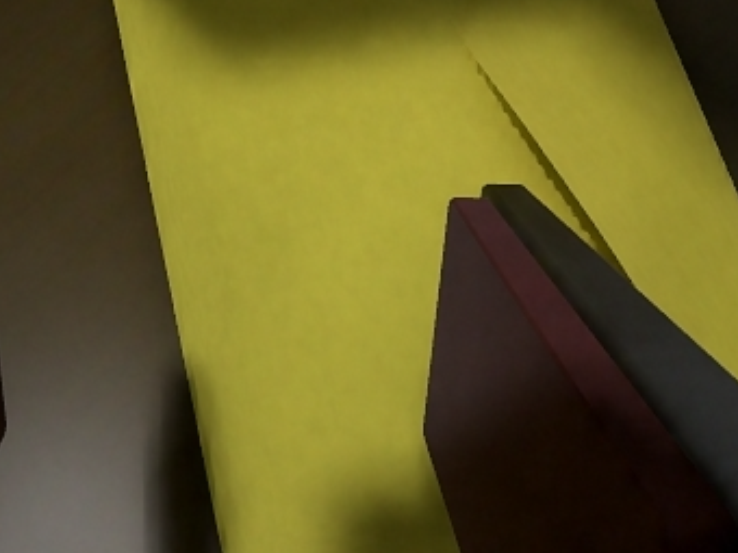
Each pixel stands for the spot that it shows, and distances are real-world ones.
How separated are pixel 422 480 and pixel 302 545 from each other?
2.2cm

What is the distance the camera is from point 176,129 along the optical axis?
0.16 metres

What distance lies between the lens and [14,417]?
0.14 meters

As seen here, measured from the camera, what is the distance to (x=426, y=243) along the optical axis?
0.16 meters

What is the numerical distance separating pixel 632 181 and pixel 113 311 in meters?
0.10

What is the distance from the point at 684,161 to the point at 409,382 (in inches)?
2.75

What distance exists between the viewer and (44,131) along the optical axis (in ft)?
0.53

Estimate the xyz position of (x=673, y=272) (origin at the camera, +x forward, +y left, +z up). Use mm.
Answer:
(161, -54, 1)

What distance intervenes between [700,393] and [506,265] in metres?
0.02

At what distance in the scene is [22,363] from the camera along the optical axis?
0.15 metres

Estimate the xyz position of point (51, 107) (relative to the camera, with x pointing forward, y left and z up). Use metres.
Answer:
(0.163, 0.061, 0.033)

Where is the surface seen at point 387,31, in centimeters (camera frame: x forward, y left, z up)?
(17.3, -0.3, 4.8)

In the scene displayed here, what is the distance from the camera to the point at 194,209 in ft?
0.51

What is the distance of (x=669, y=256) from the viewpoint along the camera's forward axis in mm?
162

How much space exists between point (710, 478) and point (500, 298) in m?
0.02

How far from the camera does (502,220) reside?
67 mm

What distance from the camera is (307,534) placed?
0.462 feet

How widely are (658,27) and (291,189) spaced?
0.08m
